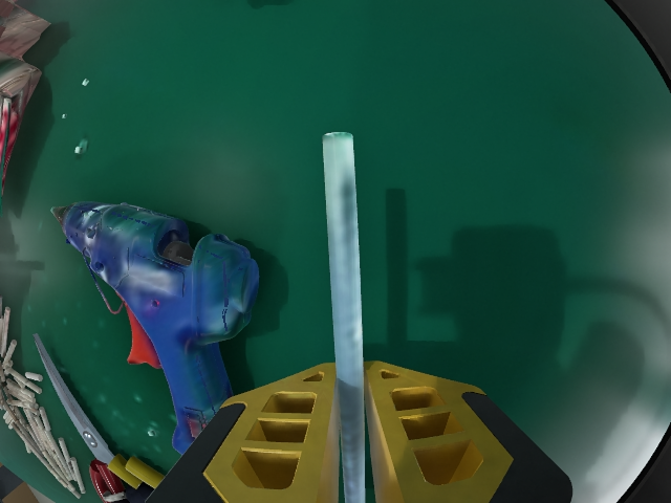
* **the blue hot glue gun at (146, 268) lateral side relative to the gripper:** left
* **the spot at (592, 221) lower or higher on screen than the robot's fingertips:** higher
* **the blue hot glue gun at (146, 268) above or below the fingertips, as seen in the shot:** above
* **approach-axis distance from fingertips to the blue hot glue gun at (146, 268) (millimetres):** 15
